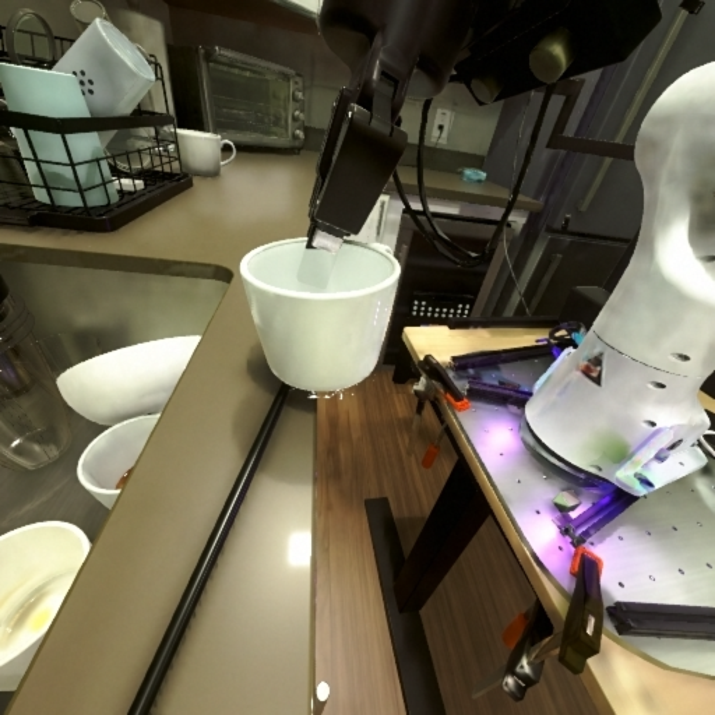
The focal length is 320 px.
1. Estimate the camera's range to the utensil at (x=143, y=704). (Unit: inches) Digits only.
3.9
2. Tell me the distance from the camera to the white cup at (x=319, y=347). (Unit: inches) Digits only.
6.6
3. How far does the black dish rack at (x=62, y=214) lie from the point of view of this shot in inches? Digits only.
15.3
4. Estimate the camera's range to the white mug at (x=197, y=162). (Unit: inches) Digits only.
29.4
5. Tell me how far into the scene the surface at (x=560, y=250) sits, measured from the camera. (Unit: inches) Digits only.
53.8
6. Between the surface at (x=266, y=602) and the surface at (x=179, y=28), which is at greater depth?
surface at (x=179, y=28)
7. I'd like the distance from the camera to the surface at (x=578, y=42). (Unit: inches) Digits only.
6.1
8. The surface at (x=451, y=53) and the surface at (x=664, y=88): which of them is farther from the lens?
surface at (x=664, y=88)
